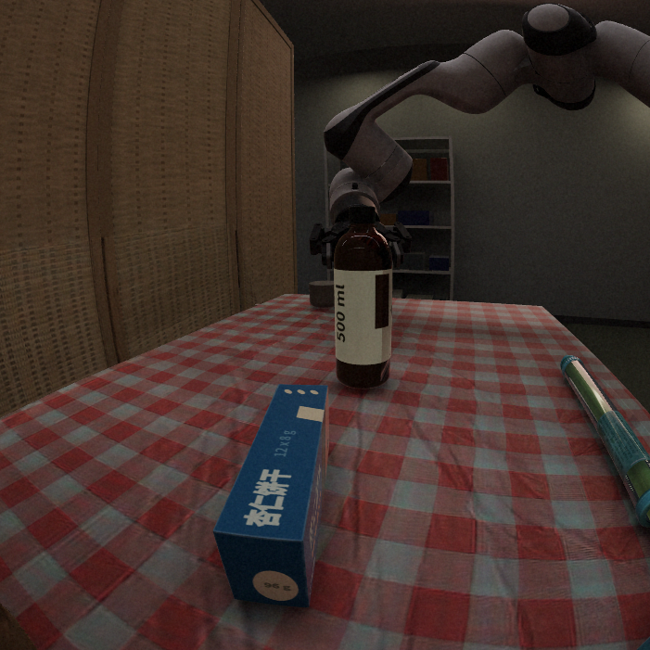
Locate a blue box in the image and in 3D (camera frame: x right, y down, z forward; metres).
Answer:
[259,513], at (-0.029, 0.085, 0.148)

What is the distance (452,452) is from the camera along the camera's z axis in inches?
11.10

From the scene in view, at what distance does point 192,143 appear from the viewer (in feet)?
2.458

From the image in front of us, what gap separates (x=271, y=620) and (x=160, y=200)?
31.40 inches

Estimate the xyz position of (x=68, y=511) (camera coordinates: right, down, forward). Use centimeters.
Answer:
(-18.8, 13.9, 19.6)

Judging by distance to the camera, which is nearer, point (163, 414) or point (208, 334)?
point (163, 414)

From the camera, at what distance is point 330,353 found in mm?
535

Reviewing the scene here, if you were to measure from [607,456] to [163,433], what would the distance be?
412 millimetres

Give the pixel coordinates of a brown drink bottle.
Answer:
(357, 347)

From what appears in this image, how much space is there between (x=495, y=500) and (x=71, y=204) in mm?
779

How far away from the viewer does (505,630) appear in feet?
0.394

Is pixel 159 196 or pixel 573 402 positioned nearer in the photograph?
pixel 573 402

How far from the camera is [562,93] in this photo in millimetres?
427

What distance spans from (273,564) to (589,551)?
7.54 inches

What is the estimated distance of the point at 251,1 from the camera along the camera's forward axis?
794 mm

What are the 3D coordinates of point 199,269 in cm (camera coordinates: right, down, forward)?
(-30.2, -13.4, 83.3)

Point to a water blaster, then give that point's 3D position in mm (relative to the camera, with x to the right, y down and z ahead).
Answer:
[639,483], at (217, 110, 167)

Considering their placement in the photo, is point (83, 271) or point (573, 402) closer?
point (573, 402)

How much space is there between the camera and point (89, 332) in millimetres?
630

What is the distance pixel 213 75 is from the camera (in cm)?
74.3
